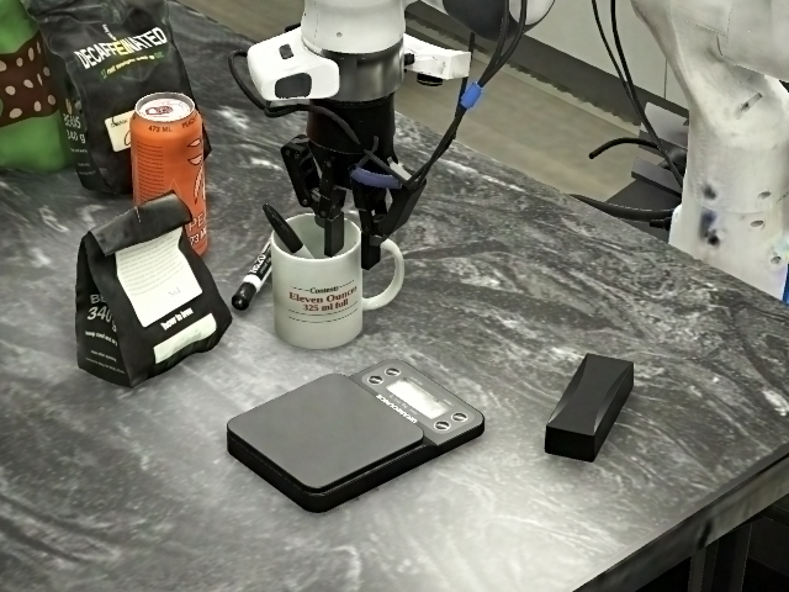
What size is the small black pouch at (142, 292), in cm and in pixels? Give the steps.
True size: about 13.0 cm
Opposite edges: (75, 321), (205, 266)
Size in the image = sqrt((205 - 75)^2 + (321 - 266)^2) = 141 px
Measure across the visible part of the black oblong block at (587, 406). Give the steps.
True size: about 5.1 cm
Opposite edges: (563, 393), (615, 421)
Size in the image = sqrt((615 - 563)^2 + (421 - 393)^2) = 59 px
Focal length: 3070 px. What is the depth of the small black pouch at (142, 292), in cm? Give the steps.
Distance = focal length * true size / size in the image = 3070 * 13.0 / 141 = 283.0 cm
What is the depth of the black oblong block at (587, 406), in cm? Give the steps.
Distance = focal length * true size / size in the image = 3070 * 5.1 / 59 = 265.4 cm
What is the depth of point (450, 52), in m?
2.65
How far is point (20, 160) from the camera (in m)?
3.01
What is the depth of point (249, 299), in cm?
280.0
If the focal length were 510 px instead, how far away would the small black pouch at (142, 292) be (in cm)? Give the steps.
Distance = focal length * true size / size in the image = 510 * 13.0 / 141 = 47.0 cm
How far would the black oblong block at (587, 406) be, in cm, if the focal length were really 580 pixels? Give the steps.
Distance = focal length * true size / size in the image = 580 * 5.1 / 59 = 50.1 cm
